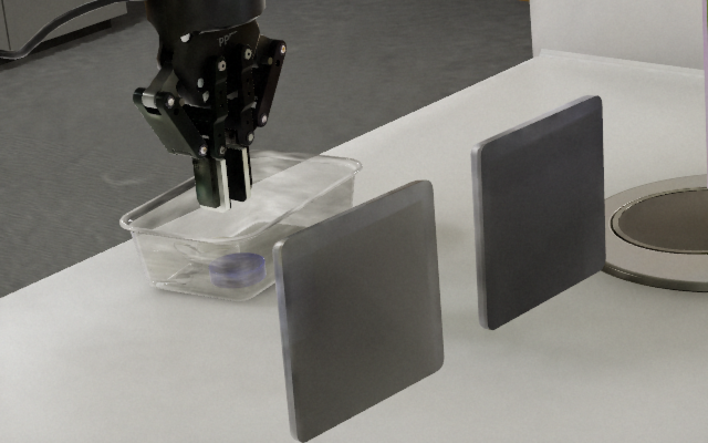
Q: Range to the round metal fixture at (638, 222)? (in cm)
A: I'd say 138 cm.
Q: For my depth test, please say which of point (510, 89) and point (246, 65) is the farther object.
A: Point (510, 89).
Q: Checking: how far is point (181, 368) from my camera right now? (in cm)
A: 123 cm.
